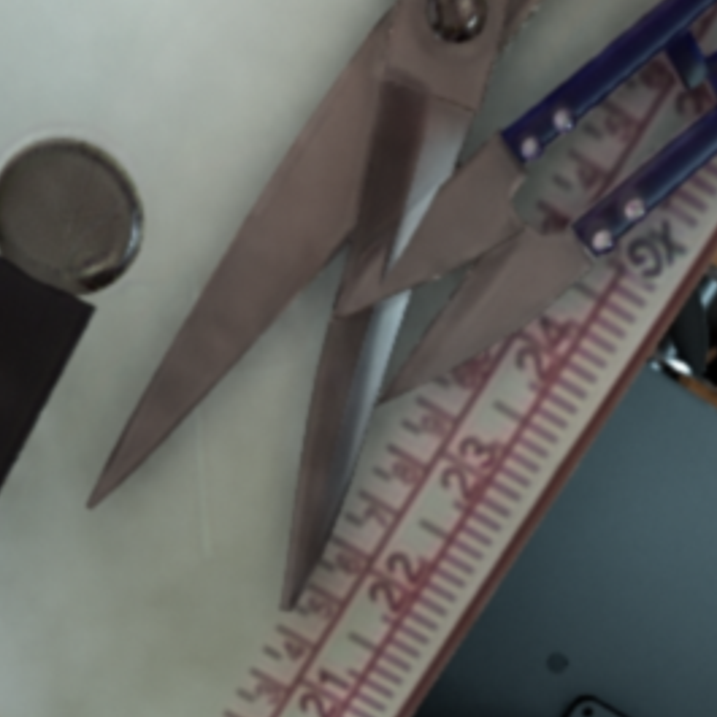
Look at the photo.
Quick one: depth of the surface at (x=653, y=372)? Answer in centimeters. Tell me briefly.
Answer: Maybe 73.8 centimetres.
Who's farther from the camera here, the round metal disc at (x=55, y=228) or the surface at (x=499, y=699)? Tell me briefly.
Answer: The surface at (x=499, y=699), I'd say.
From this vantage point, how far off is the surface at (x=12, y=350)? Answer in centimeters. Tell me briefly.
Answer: Roughly 22.4 centimetres from the viewpoint.
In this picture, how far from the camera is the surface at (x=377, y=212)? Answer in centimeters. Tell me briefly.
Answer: 21.5 centimetres from the camera.
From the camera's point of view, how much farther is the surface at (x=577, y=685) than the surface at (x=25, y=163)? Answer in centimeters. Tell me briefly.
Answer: My estimate is 51.0 centimetres.
